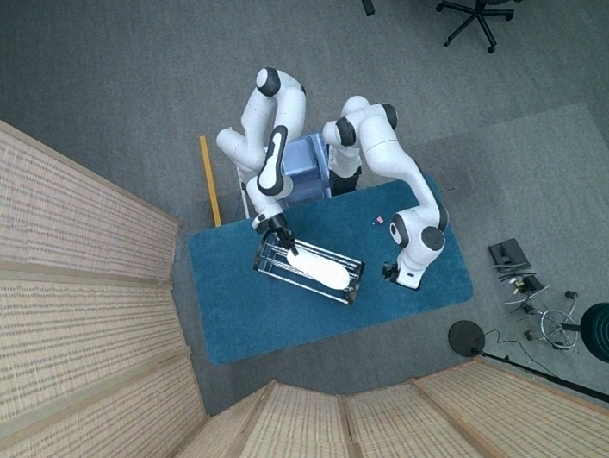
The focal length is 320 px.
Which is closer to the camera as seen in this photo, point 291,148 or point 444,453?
point 444,453

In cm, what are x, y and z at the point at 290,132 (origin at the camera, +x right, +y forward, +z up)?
(-5.0, 116.5, 35.4)

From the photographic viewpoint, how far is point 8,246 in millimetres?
1138

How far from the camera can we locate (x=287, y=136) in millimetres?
1154

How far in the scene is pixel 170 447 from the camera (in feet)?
5.44

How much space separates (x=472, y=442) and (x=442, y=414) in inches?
12.30

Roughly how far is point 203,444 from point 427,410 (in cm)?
116.0

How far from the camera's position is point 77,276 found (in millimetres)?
1468

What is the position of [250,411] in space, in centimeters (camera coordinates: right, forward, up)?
(-29.1, 167.3, -98.1)

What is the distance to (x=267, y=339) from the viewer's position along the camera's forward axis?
158.4cm

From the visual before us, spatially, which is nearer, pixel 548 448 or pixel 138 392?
pixel 548 448

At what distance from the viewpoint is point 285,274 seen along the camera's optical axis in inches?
65.02

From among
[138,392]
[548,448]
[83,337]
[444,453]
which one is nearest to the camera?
[548,448]

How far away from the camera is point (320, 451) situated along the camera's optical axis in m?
1.32

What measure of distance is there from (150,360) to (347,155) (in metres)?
1.57

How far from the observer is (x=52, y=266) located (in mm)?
1329

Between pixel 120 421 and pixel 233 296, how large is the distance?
723 mm
